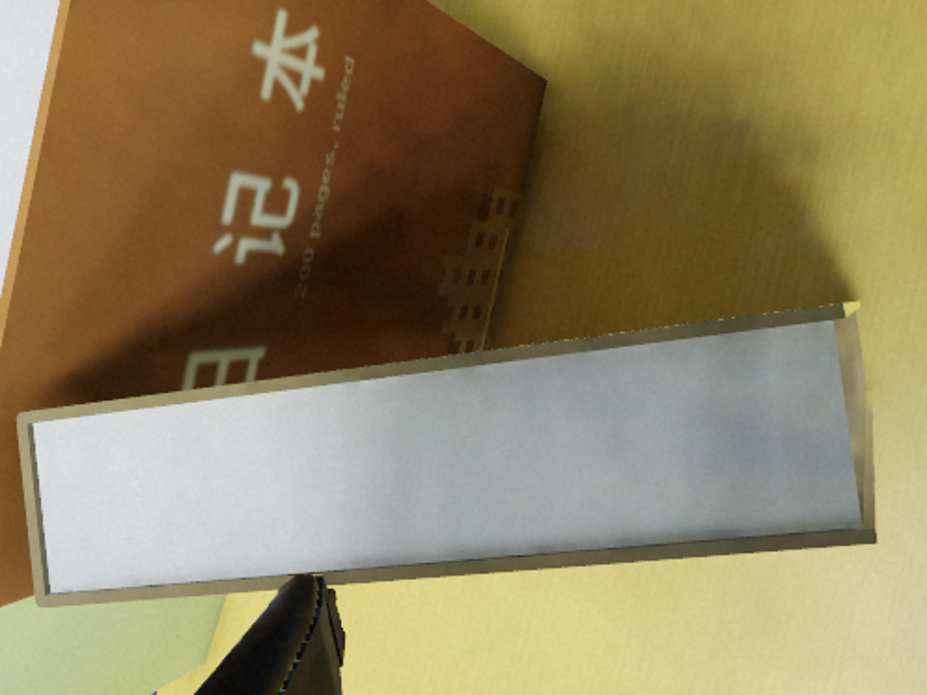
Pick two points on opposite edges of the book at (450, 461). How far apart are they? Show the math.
Actual size ≈ 3.8 cm
Edge pixels: (439, 356), (462, 575)
Apparent size = √((462 − 439)² + (575 − 356)²) = 220 px
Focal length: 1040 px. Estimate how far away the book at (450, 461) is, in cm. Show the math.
Distance from the camera = focal length × actual size / apparent size = 1040 × 3.8 / 220 = 18.0 cm
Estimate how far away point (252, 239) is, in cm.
27.4
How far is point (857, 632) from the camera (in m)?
0.423
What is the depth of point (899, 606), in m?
0.419
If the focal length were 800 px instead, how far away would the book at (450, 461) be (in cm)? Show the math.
Distance from the camera = focal length × actual size / apparent size = 800 × 3.8 / 220 = 13.8 cm
